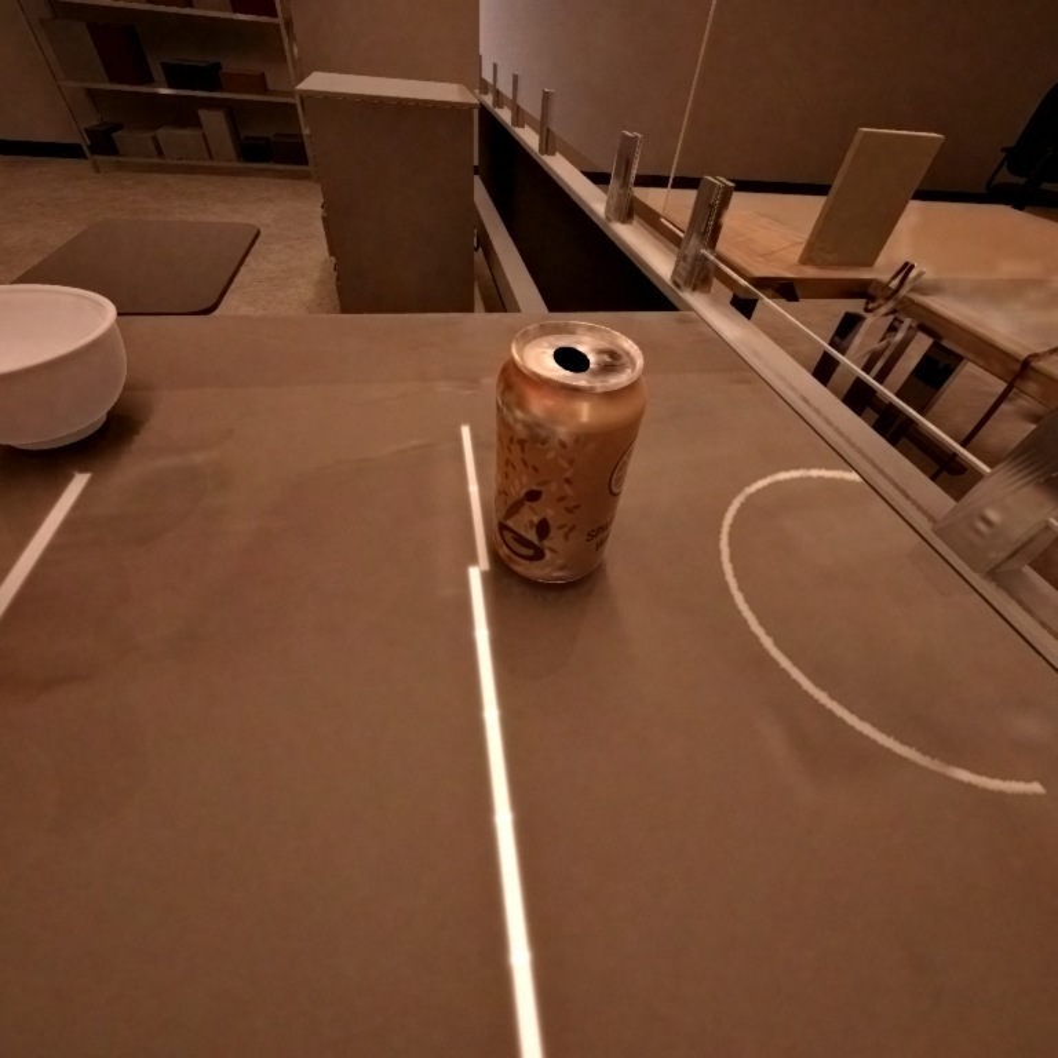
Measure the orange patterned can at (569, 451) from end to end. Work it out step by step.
Real size: about 12.6 cm
Edges: (567, 581), (573, 321)
Size in the image = sqrt((573 - 567)^2 + (581 - 321)^2) = 260 px
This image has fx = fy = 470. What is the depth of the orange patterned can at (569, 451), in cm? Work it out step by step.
Depth = focal length * real size / size in the image = 470 * 12.6 / 260 = 22.8 cm
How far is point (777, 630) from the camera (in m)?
0.25
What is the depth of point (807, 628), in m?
0.26
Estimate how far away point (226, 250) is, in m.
1.11
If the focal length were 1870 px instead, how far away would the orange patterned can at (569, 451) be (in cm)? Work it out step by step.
Depth = focal length * real size / size in the image = 1870 * 12.6 / 260 = 90.6 cm
